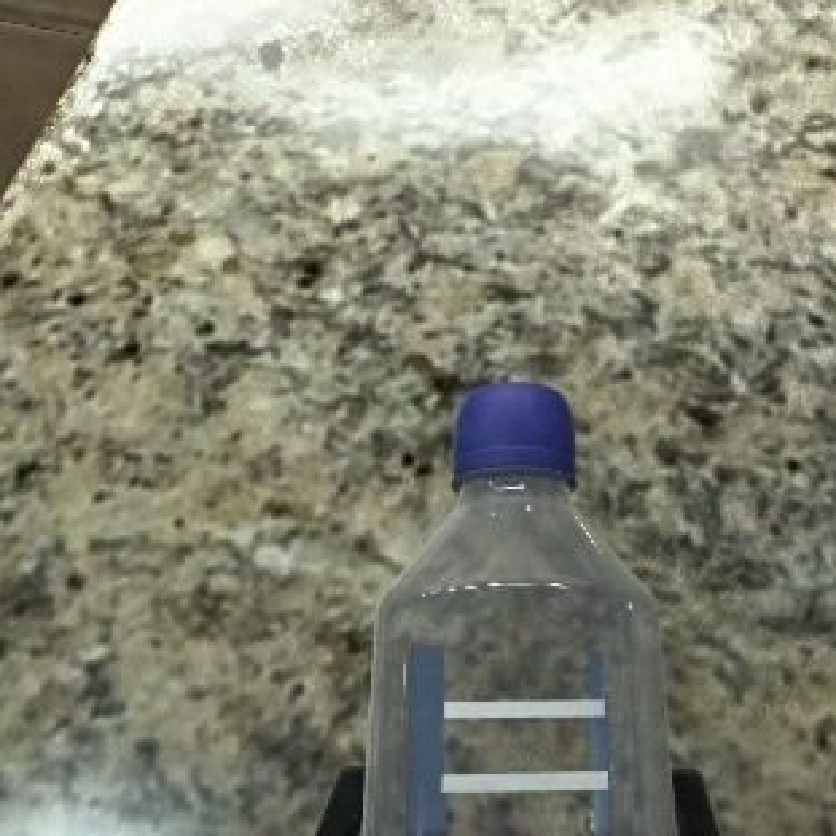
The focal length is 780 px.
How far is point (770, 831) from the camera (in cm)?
18.8
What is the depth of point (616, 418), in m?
0.23
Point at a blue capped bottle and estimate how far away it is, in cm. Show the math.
Position in the image: (538, 732)
Opposite edges: (368, 736), (668, 736)
Apparent span = 668 - 368 = 300 px
Actual span ≈ 5.8 cm
Depth = focal length × actual span / apparent span = 780 × 5.8 / 300 = 15.1 cm
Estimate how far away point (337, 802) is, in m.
0.15
